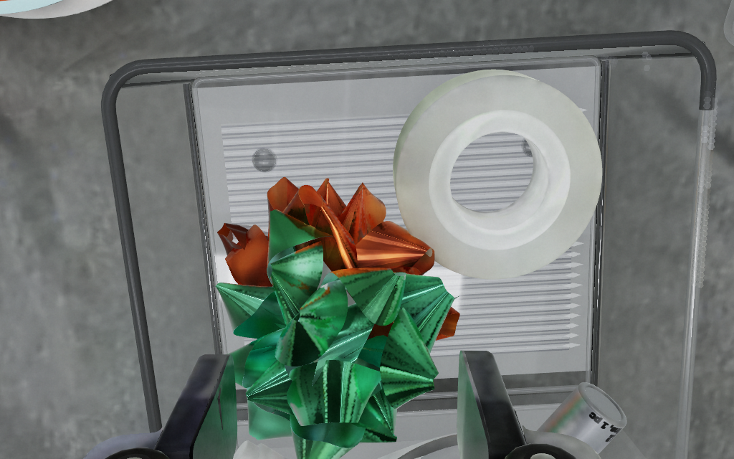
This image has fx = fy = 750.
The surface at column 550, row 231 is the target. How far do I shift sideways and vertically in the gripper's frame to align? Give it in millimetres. Go 52 mm right and 22 mm up.
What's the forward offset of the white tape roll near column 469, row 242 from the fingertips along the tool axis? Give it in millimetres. Approx. 45 mm.
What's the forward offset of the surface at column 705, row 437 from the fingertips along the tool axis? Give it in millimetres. Approx. 70 mm.
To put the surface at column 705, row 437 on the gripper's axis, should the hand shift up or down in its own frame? Shift down.
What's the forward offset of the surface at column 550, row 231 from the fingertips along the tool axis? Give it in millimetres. Approx. 45 mm.
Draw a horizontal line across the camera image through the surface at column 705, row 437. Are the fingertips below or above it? In the camera image, the fingertips are above the surface at column 705, row 437.
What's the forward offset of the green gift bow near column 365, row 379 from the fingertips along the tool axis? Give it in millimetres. Approx. 15 mm.
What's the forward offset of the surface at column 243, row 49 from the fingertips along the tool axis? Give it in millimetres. Approx. 66 mm.
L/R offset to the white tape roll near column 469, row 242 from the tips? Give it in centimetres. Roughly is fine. That's 3 cm right.
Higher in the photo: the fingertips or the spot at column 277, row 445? The fingertips are higher in the photo.
